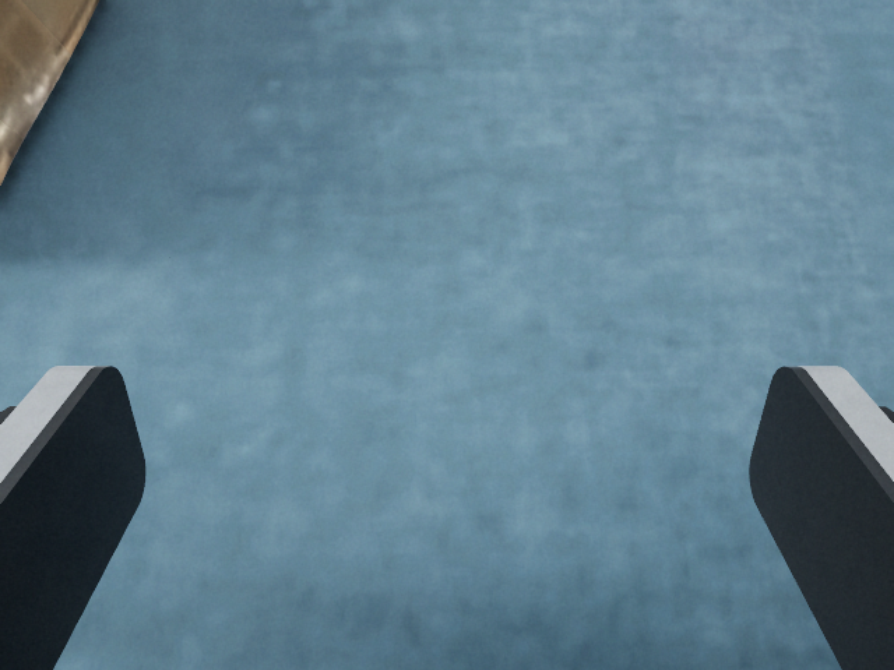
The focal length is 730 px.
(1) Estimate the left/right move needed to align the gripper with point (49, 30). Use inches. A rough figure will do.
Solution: Left 5in
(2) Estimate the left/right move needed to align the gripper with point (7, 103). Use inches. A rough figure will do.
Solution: Left 6in
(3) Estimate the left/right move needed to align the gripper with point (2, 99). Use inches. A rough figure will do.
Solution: Left 6in
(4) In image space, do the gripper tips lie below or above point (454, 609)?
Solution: Above
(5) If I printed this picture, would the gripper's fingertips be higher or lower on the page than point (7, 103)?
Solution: Lower
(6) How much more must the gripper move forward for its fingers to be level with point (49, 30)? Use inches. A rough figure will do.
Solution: 7in
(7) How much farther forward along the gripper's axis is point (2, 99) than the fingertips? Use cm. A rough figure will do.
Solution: 16cm
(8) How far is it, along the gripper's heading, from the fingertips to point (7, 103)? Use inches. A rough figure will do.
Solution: 7in
